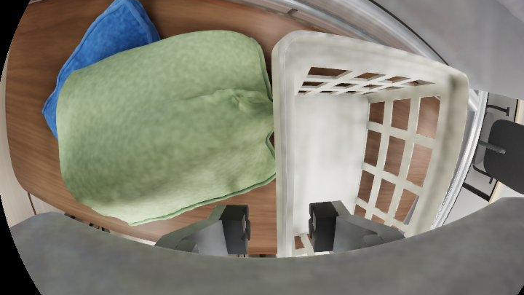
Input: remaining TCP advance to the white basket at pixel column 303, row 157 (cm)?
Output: 3.7
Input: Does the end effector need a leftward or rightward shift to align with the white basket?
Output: right
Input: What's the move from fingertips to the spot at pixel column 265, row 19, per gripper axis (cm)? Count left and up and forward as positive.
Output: [0.8, 10.2, 1.9]
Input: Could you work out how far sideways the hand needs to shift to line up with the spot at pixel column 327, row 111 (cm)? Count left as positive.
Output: -3.1
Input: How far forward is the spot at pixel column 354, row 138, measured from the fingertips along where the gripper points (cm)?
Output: 4.5
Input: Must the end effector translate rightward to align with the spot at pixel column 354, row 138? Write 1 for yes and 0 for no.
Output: 1
